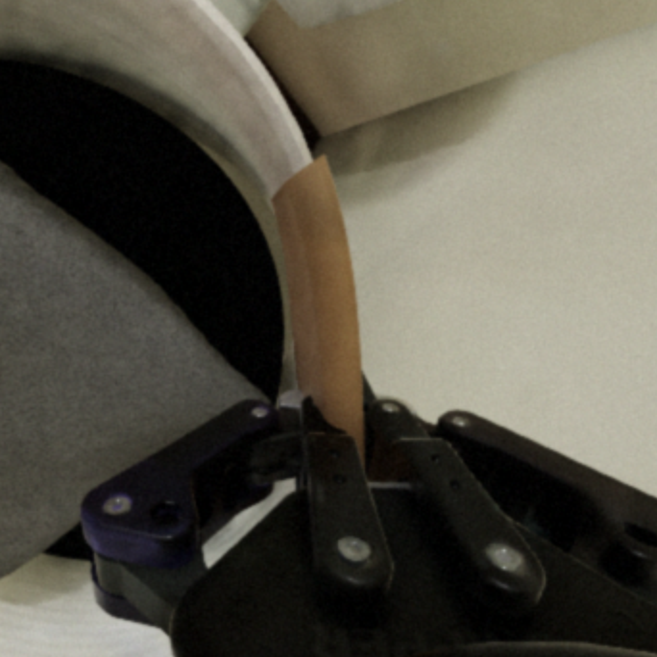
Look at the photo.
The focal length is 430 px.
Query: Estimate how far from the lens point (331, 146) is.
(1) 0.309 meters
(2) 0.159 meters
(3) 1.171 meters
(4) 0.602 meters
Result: 3
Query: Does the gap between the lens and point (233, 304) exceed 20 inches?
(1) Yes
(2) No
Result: 2
